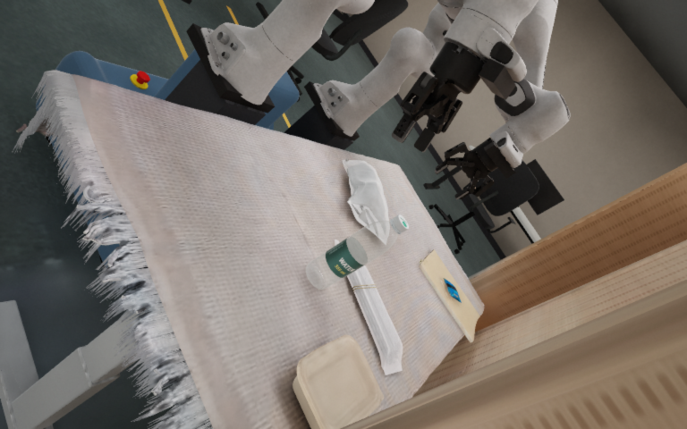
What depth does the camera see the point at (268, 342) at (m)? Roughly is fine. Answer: Close to 0.63 m.
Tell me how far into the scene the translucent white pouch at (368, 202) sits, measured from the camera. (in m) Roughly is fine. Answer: The translucent white pouch at (368, 202) sits about 1.10 m away.
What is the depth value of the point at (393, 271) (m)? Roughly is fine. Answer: Maybe 1.14 m.
